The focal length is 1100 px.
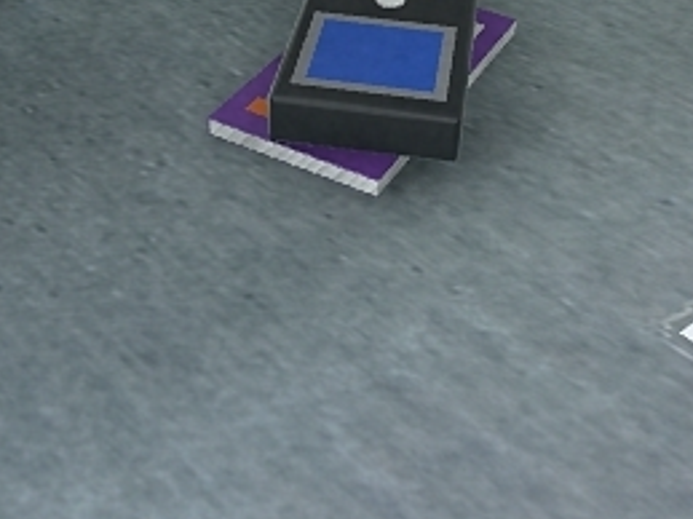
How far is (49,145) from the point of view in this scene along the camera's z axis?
1.146 ft

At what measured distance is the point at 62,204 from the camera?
1.079ft

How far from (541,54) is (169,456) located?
0.700 ft

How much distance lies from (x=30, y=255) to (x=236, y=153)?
0.238 feet

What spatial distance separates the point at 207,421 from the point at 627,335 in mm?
113

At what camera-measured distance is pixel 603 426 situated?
0.275 metres

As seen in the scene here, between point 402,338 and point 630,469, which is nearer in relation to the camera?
point 630,469

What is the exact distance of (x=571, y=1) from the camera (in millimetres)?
430

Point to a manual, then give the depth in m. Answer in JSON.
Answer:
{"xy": [351, 167], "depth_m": 0.335}

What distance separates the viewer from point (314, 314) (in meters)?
0.300

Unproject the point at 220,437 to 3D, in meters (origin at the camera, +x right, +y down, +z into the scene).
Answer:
(-0.030, 0.042, 0.269)

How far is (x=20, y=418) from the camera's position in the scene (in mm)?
271

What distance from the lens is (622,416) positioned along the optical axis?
10.94 inches

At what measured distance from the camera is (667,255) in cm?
32.2

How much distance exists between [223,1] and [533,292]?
0.185 metres

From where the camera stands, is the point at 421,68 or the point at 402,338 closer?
the point at 402,338

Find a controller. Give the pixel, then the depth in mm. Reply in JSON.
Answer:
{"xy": [375, 54], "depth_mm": 347}

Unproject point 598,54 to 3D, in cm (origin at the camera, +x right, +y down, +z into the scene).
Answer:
(9.3, -7.6, 40.1)
